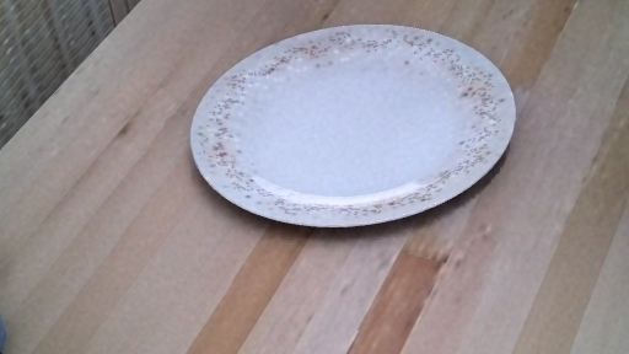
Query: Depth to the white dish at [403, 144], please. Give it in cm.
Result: 97.8 centimeters
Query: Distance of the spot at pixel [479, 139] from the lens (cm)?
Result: 95.6 centimeters
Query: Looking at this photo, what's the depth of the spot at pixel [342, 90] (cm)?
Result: 104.1 centimeters
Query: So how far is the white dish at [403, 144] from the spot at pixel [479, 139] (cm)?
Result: 6.0 centimeters
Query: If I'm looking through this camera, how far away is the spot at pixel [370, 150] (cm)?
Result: 97.7 centimeters
